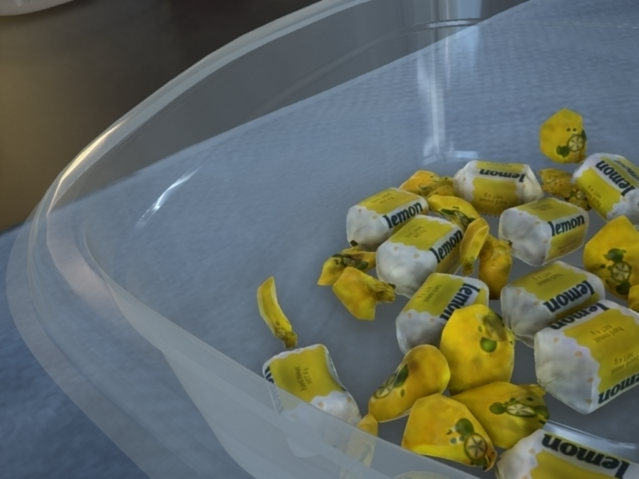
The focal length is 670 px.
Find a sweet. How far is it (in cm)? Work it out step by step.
Pixel: (564, 232)
Edges: (512, 207), (547, 262)
Size in pixels = √((547 - 512)² + (262 - 207)²) = 65 px
Physical size ≈ 1.6 cm
Depth = focal length · physical size / size in pixels = 670 · 1.6 / 65 = 16.5 cm
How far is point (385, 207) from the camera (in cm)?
16.8
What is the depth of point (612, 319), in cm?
12.7
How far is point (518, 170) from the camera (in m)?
0.179
